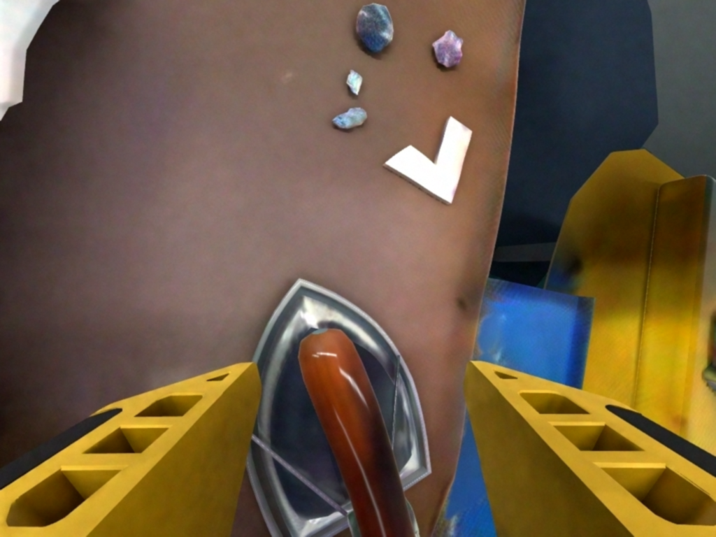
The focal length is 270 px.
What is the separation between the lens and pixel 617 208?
15.62 inches

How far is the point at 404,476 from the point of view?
0.742 ft

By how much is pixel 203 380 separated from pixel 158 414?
0.038 ft

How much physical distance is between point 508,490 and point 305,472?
0.158 meters

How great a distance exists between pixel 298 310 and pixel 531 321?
260 millimetres

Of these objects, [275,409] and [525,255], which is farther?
[525,255]

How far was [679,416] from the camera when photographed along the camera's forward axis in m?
0.328

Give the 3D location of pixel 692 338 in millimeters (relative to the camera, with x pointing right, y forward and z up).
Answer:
(412, 333, -86)

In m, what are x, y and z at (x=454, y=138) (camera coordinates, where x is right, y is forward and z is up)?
(0.090, 0.251, 0.121)

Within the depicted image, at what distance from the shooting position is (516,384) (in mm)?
70

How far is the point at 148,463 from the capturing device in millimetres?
45

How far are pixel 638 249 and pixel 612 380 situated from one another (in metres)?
0.195

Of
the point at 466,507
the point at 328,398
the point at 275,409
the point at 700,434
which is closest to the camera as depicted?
the point at 328,398

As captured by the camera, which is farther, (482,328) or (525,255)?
(525,255)

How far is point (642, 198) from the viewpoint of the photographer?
39.9cm

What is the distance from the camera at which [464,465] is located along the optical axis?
26.8 cm

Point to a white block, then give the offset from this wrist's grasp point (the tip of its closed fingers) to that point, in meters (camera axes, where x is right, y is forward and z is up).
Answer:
(405, 162), offset (0.040, 0.142, 0.126)

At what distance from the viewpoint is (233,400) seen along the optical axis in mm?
74
